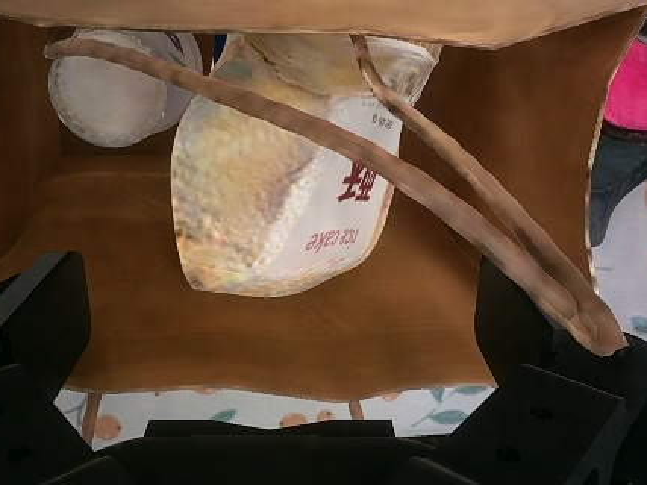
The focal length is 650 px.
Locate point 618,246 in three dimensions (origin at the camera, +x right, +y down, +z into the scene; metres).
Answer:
(0.209, 0.003, 0.469)

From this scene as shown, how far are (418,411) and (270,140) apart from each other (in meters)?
0.360

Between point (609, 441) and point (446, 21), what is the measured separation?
117mm

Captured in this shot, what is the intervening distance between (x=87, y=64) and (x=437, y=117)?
161 mm

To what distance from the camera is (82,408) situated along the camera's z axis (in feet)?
1.511

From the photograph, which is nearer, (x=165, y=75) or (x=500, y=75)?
(x=165, y=75)

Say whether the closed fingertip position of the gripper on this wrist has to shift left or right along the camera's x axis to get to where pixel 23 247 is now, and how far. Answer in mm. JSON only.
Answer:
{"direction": "left", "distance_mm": 111}

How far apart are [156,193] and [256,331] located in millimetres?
125

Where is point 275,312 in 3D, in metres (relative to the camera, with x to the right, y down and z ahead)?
(-0.016, 0.024, 0.220)

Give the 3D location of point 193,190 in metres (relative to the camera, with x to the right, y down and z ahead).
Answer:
(-0.041, -0.016, 0.202)

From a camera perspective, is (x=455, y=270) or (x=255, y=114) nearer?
(x=255, y=114)

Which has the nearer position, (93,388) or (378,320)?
(93,388)

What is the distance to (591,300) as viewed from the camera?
0.243 ft

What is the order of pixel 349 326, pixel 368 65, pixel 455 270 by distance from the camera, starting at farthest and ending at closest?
pixel 455 270 > pixel 349 326 > pixel 368 65

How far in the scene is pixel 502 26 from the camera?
16.4cm

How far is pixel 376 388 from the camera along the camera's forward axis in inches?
7.41

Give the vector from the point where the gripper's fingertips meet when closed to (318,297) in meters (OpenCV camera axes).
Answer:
(0.007, 0.011, 0.087)

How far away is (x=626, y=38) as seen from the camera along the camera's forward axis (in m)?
0.160

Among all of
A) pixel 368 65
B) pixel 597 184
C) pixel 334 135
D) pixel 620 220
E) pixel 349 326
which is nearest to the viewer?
pixel 334 135

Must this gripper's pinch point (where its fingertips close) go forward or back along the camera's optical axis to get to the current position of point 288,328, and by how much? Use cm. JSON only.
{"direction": "forward", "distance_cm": 6.5}

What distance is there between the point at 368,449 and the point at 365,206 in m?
0.146

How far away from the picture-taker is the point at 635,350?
9.7 cm

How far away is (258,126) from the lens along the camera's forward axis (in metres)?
0.185

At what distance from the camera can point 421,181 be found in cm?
8.0

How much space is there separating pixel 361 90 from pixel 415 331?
0.080 meters

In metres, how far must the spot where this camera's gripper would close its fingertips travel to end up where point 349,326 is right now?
0.075

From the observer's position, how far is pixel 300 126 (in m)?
0.089
